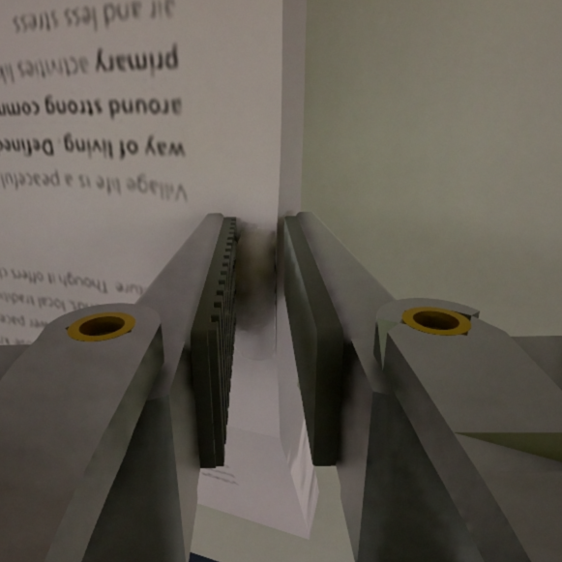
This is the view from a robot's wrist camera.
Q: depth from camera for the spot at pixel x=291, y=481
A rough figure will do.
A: About 0.15 meters from the camera.
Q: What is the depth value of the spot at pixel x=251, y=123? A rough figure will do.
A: 0.10 meters.
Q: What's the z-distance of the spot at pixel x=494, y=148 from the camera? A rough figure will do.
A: I'd say 0.21 meters.
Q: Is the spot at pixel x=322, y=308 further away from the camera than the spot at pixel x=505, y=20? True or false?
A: false
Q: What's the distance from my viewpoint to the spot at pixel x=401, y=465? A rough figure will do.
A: It's 0.04 meters away.
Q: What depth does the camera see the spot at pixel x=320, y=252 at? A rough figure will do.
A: I'd say 0.08 meters.
